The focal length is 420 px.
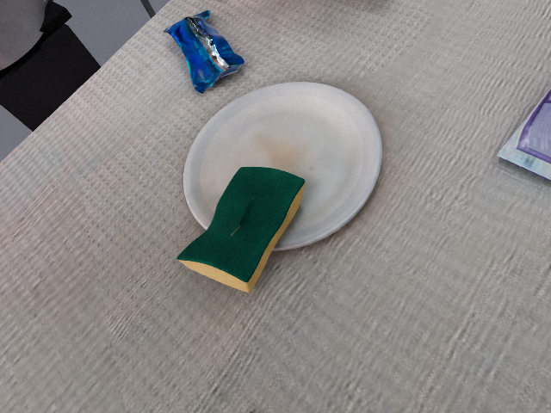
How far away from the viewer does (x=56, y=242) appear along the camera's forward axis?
0.401 meters

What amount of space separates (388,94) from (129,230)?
26.9cm

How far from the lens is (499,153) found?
327 millimetres

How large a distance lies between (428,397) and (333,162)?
19.3cm

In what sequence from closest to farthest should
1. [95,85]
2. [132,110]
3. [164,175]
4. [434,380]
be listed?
[434,380] < [164,175] < [132,110] < [95,85]

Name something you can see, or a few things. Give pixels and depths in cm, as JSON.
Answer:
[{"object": "blue plastic packet", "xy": [213, 48], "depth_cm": 44.0}, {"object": "yellow green sponge", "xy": [240, 230], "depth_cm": 30.9}]

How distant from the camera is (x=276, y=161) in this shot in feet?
1.246

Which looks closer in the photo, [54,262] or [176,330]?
[176,330]

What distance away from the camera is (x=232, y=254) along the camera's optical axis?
0.294 meters

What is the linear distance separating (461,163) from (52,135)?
1.399ft

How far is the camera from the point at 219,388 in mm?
299

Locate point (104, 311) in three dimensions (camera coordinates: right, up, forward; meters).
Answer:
(-0.143, -0.088, 0.352)

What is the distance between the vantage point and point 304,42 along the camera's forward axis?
0.446 metres

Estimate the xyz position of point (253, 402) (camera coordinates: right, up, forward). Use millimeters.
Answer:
(-15, -135, 290)

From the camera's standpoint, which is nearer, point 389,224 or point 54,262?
point 389,224

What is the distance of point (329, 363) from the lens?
29.0 cm

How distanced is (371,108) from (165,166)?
0.203 m

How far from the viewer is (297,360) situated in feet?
0.973
